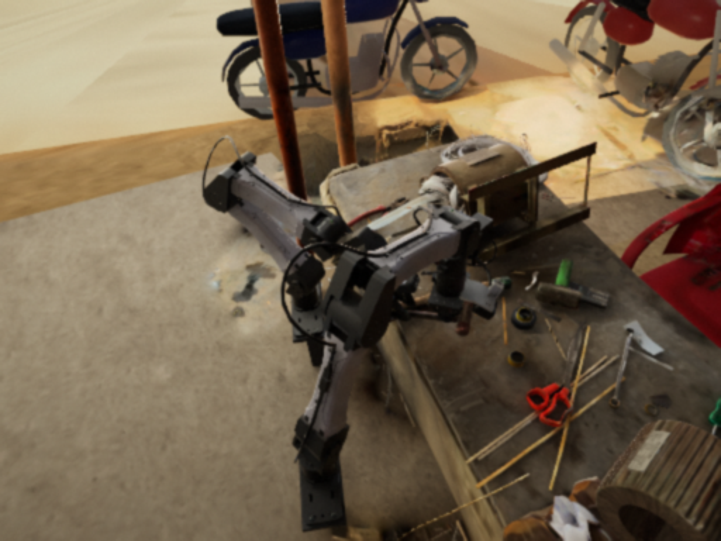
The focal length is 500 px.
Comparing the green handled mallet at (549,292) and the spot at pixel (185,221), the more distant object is the spot at pixel (185,221).
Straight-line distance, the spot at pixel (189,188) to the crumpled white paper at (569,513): 1.77 m.
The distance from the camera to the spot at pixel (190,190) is 2.05 m.
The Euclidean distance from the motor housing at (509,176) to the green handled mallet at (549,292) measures 0.29 m.
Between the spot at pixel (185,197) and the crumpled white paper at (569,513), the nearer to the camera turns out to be the crumpled white paper at (569,513).
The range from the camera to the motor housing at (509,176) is 1.18 m.
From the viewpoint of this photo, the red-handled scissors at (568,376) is 1.07 m away.
